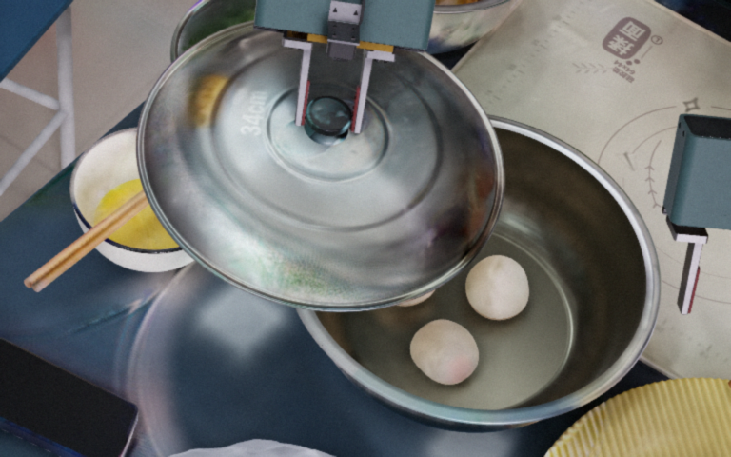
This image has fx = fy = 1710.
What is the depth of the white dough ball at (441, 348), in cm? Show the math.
Real size ~ 6.2 cm
Edge pixels: (421, 328), (469, 375)
Size in pixels = sqrt((469 - 421)**2 + (375 - 328)**2) = 67 px
Distance = focal length * real size / size in pixels = 1710 * 6.2 / 67 = 158.2 cm
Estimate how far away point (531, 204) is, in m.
1.69
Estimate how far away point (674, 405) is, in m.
1.58
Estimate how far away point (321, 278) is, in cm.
145.1
